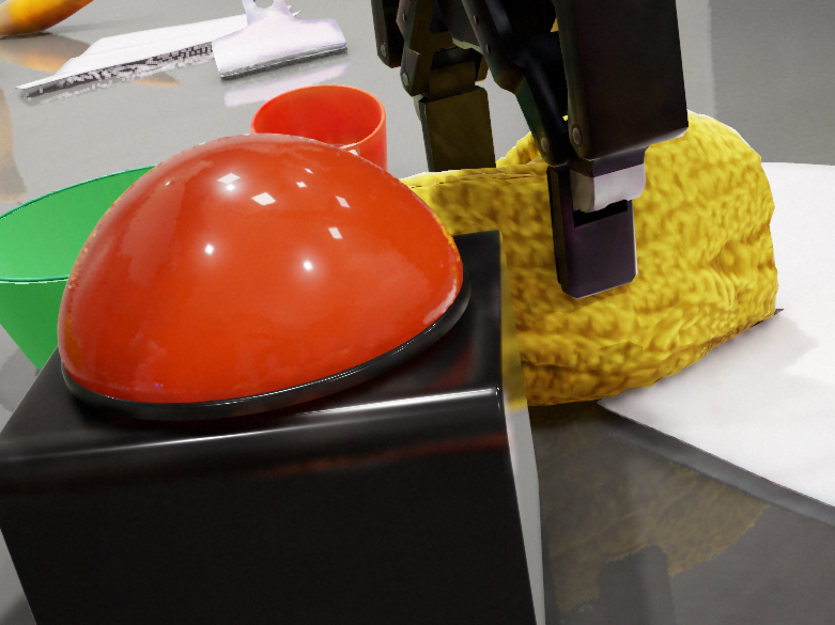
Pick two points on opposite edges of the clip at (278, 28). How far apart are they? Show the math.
Actual span: about 7.8 cm
Edge pixels: (211, 44), (320, 19)
Span in pixels = sqrt((320 - 211)^2 + (44 - 19)^2) = 112 px
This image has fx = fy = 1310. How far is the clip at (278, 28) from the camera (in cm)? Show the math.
Distance from the camera = focal length * actual span / span in pixels = 1310 * 7.8 / 112 = 91.2 cm
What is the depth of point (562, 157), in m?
0.330
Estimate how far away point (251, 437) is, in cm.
25.2
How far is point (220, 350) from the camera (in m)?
0.247
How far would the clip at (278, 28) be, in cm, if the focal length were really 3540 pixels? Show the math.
Distance from the camera = focal length * actual span / span in pixels = 3540 * 7.8 / 112 = 246.5 cm
